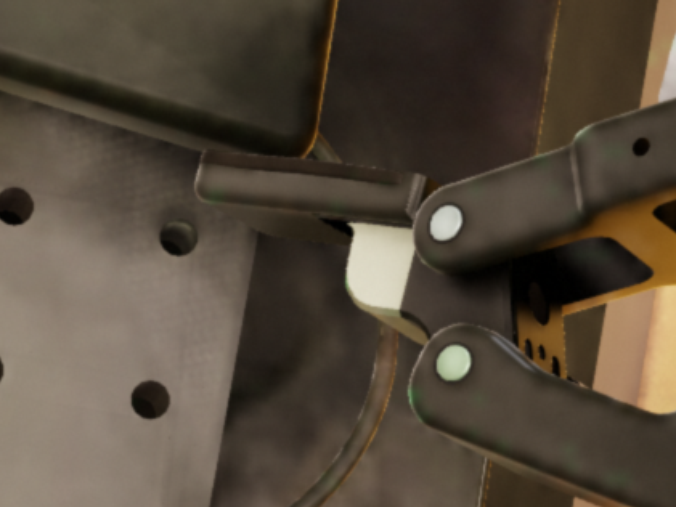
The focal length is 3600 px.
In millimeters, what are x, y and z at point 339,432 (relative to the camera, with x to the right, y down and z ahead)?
(0, 28, 558)

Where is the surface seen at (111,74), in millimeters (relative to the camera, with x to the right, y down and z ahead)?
(-33, -26, 525)

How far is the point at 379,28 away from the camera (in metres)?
0.570

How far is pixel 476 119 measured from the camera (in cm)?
57.0

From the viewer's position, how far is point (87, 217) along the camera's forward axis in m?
0.538

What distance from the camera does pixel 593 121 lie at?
1350 mm

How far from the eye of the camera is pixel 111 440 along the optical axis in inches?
20.97

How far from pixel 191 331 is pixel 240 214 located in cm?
4.5

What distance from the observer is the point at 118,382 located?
53.4cm

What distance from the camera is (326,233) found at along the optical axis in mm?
495

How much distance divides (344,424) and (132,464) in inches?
1.61

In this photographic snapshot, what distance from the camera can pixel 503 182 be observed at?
1.517 ft

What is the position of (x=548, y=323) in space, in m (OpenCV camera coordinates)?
(0.028, 0.009, 0.472)

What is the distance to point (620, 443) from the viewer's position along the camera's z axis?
17.42 inches
